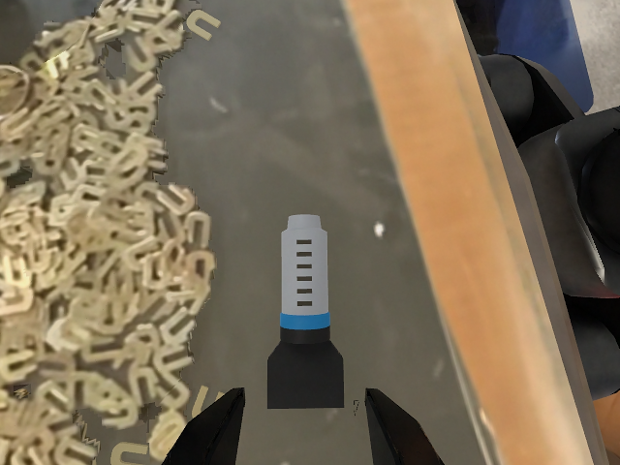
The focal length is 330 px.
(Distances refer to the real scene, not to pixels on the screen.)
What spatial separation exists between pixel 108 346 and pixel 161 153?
0.063 metres

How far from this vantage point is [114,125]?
0.354ft

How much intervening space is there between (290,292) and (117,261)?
5.5 cm

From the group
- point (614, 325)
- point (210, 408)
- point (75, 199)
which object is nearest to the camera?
point (210, 408)

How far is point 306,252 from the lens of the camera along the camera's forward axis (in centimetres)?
9.6

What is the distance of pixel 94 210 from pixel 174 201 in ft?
0.080

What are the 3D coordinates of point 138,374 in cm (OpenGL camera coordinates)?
(-5.3, -4.4, -10.1)

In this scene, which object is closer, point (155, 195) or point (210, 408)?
point (210, 408)

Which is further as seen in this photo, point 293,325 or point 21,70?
point 21,70

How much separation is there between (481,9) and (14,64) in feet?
3.003

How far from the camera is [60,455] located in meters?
0.098

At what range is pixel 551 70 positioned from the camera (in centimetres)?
68.2

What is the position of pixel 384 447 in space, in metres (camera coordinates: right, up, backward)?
(0.016, -0.047, -0.071)

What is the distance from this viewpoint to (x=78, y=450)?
0.323 feet

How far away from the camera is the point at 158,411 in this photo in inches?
4.13

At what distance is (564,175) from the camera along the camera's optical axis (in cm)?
22.5

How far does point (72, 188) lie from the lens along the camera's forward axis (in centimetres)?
10.3
